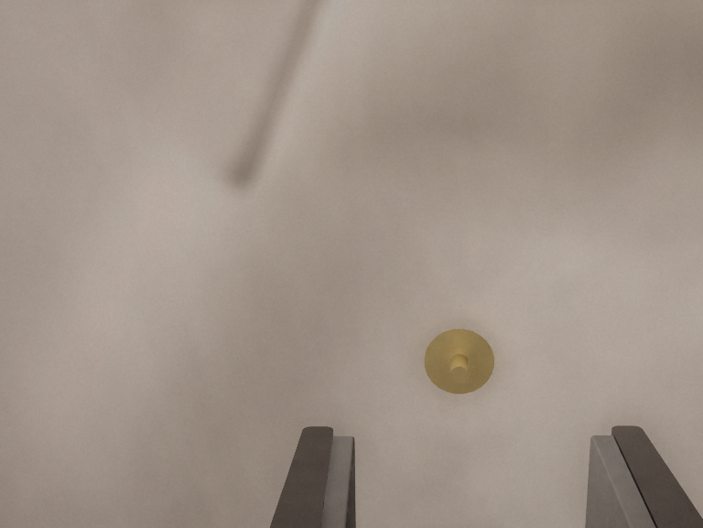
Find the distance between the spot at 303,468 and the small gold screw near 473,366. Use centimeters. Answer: 4.8 cm
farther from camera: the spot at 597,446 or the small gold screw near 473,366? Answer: the small gold screw near 473,366
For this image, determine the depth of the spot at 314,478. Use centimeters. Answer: 12.8 cm
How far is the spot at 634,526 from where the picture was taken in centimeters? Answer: 11.6 cm
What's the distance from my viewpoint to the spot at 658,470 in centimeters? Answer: 12.8 cm
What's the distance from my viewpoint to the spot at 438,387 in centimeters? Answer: 17.1 cm
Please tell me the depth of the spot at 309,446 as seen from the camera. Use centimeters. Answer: 13.7 cm
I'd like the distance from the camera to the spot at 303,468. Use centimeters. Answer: 13.1 cm
